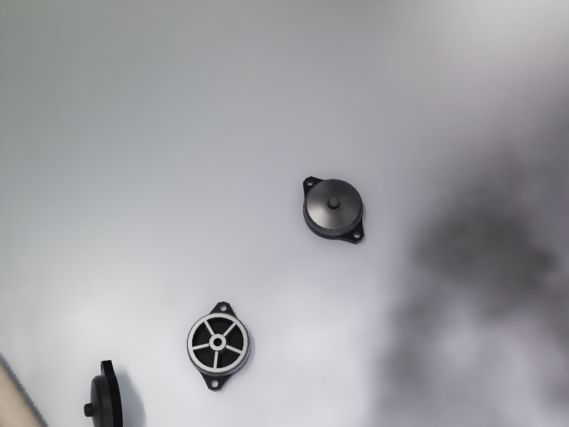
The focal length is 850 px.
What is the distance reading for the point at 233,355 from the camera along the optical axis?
10.00 inches

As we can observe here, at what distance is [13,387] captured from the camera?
24.8cm

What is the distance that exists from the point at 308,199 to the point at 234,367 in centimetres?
5.7

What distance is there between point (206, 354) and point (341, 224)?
0.057 m

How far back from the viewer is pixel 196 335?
255 millimetres

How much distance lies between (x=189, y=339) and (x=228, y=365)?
0.014 metres

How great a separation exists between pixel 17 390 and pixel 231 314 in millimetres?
66

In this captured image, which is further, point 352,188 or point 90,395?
point 352,188

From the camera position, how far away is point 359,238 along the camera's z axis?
26.6cm

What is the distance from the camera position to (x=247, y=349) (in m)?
0.251

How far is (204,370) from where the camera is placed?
24.9 cm

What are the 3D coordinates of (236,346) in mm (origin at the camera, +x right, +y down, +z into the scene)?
(-14, 40, 255)

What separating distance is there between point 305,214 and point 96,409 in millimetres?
86

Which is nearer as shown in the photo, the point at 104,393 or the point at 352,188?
the point at 104,393

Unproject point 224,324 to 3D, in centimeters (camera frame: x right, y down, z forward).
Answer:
(-1.8, 3.3, 25.8)

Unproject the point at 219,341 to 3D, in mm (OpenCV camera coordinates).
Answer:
(-19, 38, 255)

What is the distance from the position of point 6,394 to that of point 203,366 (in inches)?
2.23

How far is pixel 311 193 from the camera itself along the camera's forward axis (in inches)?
10.58

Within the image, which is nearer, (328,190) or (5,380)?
(5,380)

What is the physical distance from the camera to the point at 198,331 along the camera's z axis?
0.255m

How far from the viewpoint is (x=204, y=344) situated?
252 millimetres
